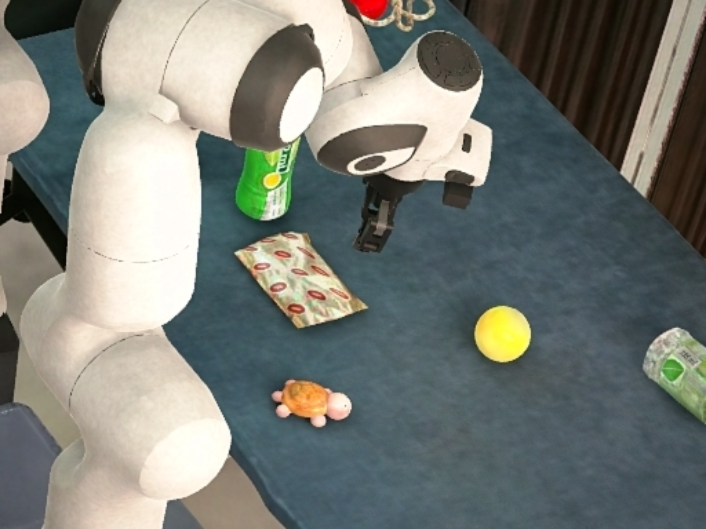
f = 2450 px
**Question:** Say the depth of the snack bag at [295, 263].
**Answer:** 9.4 ft

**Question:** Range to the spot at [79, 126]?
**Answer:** 10.0 ft

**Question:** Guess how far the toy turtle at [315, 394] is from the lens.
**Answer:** 8.8 ft

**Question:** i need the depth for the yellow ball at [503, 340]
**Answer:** 9.1 ft

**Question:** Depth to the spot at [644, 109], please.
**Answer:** 10.7 ft

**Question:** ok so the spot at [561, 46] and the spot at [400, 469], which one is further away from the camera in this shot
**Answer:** The spot at [561, 46]

